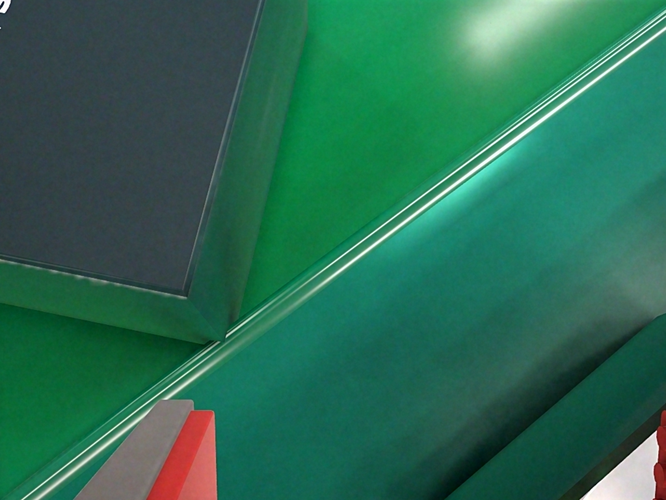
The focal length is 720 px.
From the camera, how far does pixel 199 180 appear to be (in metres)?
0.14

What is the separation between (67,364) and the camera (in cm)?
20.7

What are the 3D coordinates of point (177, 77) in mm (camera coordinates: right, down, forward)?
(-32, -36, 149)

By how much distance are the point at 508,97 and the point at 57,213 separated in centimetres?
15.1

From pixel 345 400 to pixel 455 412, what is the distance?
3.0 cm

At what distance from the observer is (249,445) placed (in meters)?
0.19

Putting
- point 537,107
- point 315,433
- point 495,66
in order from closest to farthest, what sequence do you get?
point 315,433 < point 537,107 < point 495,66

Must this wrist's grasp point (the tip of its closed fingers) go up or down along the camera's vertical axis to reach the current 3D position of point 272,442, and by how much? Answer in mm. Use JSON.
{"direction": "down", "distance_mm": 19}

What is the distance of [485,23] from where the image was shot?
24.1 cm

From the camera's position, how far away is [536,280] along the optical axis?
0.664ft

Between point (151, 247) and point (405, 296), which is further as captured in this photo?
point (405, 296)

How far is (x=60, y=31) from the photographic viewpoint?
151 millimetres

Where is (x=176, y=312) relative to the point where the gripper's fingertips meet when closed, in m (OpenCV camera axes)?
(-0.048, -0.017, 0.059)

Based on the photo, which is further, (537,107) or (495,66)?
(495,66)

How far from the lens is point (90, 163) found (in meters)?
0.14

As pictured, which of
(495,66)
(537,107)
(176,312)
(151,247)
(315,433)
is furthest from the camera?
(495,66)

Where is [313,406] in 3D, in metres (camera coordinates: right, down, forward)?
(-0.005, 0.042, 0.192)

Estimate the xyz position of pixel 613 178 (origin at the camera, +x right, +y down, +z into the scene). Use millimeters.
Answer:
(83, -21, 211)

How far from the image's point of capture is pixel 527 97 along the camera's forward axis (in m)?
0.23

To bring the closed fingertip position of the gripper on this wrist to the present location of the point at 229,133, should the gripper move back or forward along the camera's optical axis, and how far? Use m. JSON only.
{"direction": "forward", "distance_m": 0.047}

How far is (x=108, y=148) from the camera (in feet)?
0.47

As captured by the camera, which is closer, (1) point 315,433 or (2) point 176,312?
(2) point 176,312

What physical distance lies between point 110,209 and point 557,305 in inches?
4.90

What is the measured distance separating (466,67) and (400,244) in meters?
0.07

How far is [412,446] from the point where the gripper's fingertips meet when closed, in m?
0.09

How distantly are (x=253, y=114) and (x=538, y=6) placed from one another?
12.5 cm

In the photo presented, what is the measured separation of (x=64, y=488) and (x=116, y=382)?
0.106ft
